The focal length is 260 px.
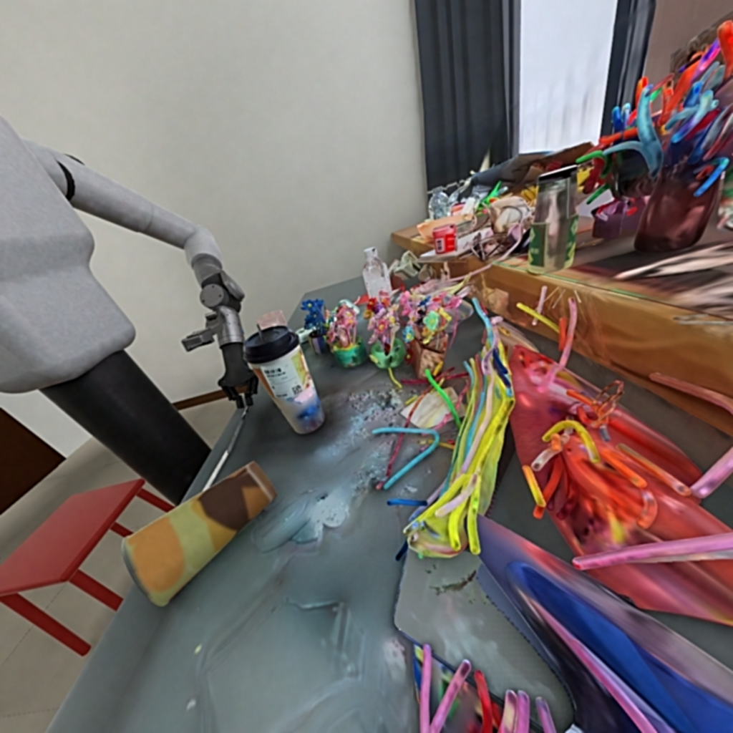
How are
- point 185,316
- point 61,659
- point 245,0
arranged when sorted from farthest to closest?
point 185,316
point 245,0
point 61,659

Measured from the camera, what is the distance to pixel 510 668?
0.597ft

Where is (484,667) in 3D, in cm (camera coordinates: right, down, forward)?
(8.5, 21.6, 18.6)

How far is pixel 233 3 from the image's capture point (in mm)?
1237

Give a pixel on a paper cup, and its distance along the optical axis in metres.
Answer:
[165,573], 0.266 metres

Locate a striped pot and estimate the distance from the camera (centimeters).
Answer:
(320, 344), 70.5 centimeters

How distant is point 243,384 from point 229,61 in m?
1.819

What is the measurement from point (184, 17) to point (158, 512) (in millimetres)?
2504

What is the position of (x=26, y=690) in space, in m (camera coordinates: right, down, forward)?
(-1.175, 1.118, 0.893)

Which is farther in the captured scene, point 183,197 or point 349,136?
point 183,197

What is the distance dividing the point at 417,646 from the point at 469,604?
5.2 centimetres

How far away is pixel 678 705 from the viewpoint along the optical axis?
0.138 meters

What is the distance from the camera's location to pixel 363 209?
167.9 cm

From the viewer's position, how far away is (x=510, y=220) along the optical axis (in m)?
0.544

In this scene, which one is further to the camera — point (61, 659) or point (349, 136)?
point (349, 136)

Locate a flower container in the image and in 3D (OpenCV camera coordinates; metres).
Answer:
[421, 321], at (0.093, -0.075, 0.433)

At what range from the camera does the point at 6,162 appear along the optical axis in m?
0.366

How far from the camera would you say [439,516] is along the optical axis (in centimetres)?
20.8

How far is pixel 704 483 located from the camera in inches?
6.43

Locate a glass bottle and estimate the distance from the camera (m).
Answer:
[561, 212], 0.356 m

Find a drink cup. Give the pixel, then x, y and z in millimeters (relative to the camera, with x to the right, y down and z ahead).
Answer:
(293, 386), at (-115, 32, 407)

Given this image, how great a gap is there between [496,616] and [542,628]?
4.1 cm
